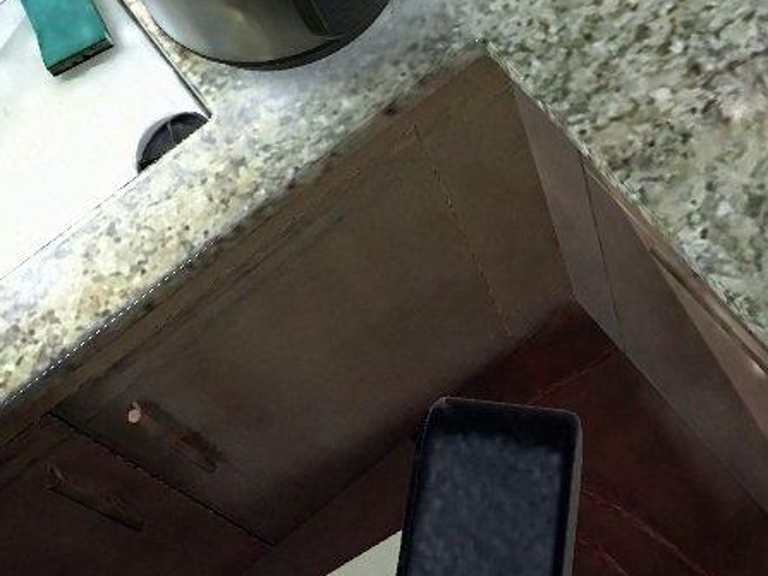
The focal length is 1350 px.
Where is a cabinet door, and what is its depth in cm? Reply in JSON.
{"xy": [229, 399], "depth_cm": 134.8}
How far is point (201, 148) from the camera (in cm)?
111.4
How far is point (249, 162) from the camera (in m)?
1.099
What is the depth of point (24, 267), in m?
1.092
